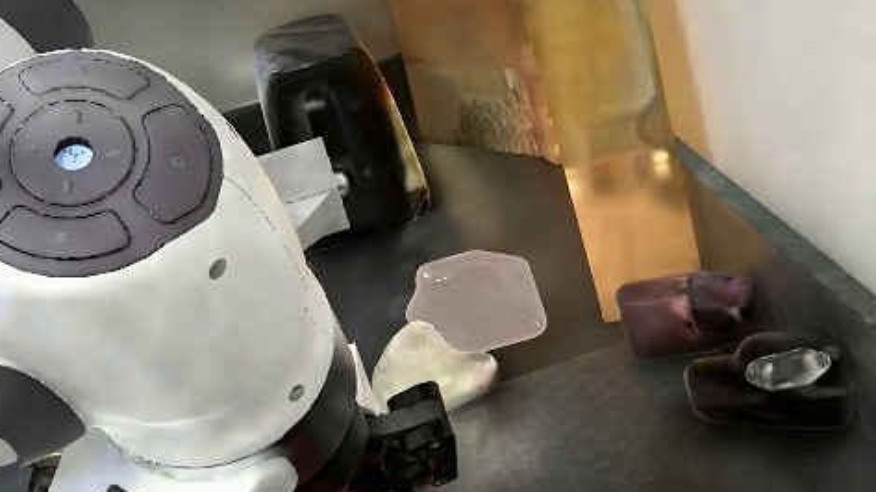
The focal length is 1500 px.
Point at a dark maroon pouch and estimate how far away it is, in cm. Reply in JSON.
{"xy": [658, 320], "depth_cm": 110.6}
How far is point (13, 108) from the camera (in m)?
0.40
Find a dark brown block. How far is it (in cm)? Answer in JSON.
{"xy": [780, 381], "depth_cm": 92.0}
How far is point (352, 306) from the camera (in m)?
1.39
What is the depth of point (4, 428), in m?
0.44
